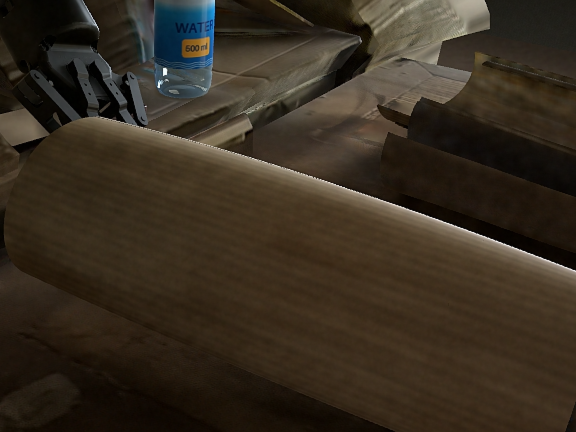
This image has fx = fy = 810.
### What is the depth value of the water bottle at (187, 72) (inches)? Round it.
34

### what depth is the long beige tube at (305, 260) at
Measure in inches. Round it.
19

### Between point (156, 357) and point (557, 309), which is further from where the shot was taken?
point (156, 357)

### Quick one: depth of point (295, 269) (inches)? Round it.
19

### What's the distance between the water bottle at (187, 72) and the long beige tube at (305, 260) (inches)? Round it.
17

### Quick one: depth of point (3, 427) (inches)? Round it.
20

### From this vantage point, how far off is point (368, 343) (inches)? Round it.
18

### Please tell me the depth of point (201, 213) as seen from the camera. Measure in inches. Round it.
20

